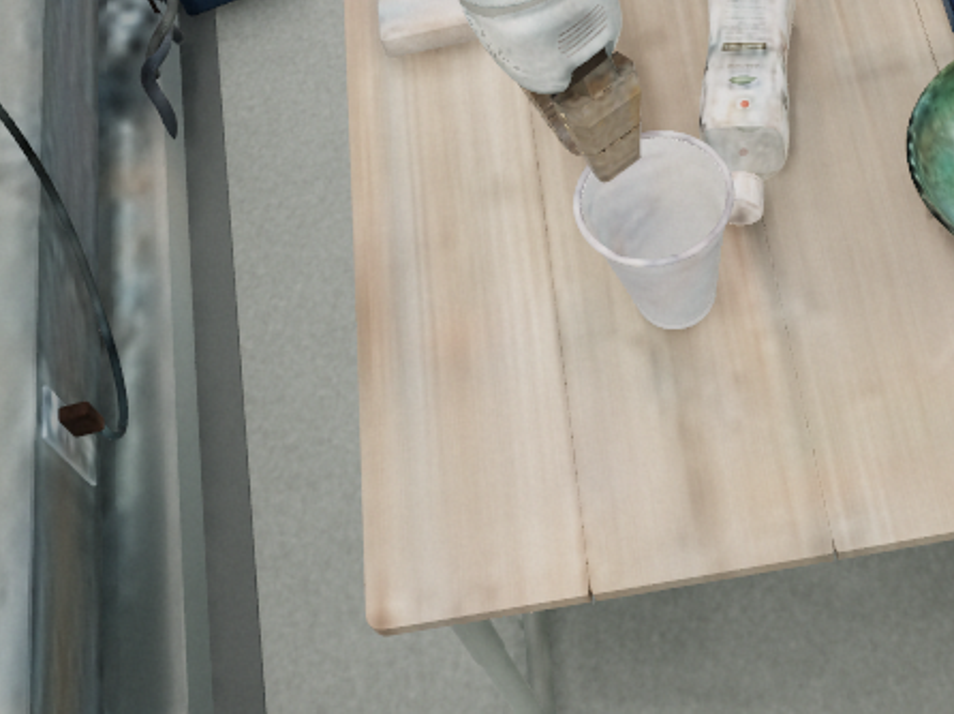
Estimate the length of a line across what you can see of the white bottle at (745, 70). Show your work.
Physical span ≈ 6.0 cm
Opposite edges: (704, 68), (786, 72)
Span in the image = √((786 - 704)² + (72 - 68)²) = 82 px
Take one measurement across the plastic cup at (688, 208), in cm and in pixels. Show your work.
Physical span ≈ 9.5 cm
Opposite edges: (612, 266), (731, 176)
Span in the image = √((731 - 612)² + (266 - 176)²) = 149 px
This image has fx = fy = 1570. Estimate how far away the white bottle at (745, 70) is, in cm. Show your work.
Distance = focal length × physical span / span in the image = 1570 × 6.0 / 82 = 114.9 cm
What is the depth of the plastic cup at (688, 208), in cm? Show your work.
Distance = focal length × physical span / span in the image = 1570 × 9.5 / 149 = 100.1 cm
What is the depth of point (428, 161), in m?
1.202
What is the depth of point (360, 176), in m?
1.202
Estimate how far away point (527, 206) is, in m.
1.168
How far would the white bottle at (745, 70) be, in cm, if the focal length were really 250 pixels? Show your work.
Distance = focal length × physical span / span in the image = 250 × 6.0 / 82 = 18.3 cm
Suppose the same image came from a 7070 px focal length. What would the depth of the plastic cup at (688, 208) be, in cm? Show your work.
Distance = focal length × physical span / span in the image = 7070 × 9.5 / 149 = 450.8 cm
